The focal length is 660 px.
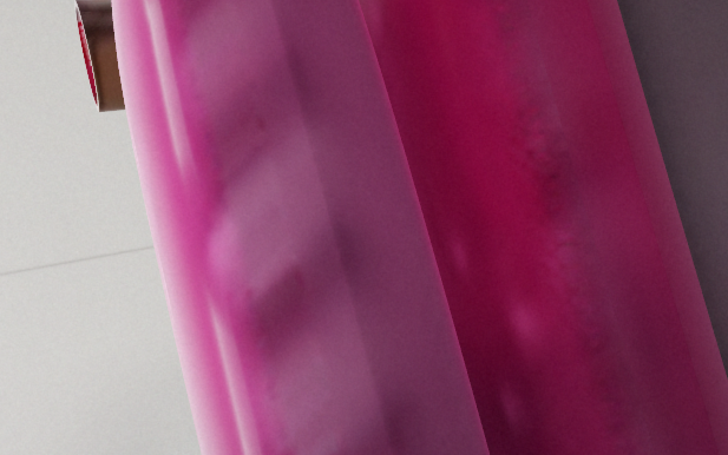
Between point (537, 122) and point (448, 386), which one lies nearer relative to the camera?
point (448, 386)

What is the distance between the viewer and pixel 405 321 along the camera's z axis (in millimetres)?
71

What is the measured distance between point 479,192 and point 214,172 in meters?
0.043

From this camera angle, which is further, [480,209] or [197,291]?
[480,209]

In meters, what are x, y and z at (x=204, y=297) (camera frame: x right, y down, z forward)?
(-0.018, 0.008, 0.074)

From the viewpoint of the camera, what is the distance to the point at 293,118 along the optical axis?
7.2 centimetres

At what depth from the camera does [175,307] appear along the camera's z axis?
8.4 centimetres

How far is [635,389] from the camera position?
0.085m

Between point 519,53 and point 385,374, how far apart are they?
0.051 metres

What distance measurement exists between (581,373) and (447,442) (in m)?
0.029

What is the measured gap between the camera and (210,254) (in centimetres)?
7.2

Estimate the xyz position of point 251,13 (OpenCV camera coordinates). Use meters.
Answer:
(-0.012, -0.023, 0.075)

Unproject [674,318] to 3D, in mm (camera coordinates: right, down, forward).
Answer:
(42, 12, 87)

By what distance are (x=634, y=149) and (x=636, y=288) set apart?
0.019 m

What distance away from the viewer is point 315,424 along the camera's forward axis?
0.066 metres

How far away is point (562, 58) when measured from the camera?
0.304 feet

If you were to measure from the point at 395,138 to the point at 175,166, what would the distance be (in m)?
0.026

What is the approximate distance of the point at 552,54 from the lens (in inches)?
3.65

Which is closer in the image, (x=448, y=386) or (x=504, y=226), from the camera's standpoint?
(x=448, y=386)

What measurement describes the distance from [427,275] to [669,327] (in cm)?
3.6

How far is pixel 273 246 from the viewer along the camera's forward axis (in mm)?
70
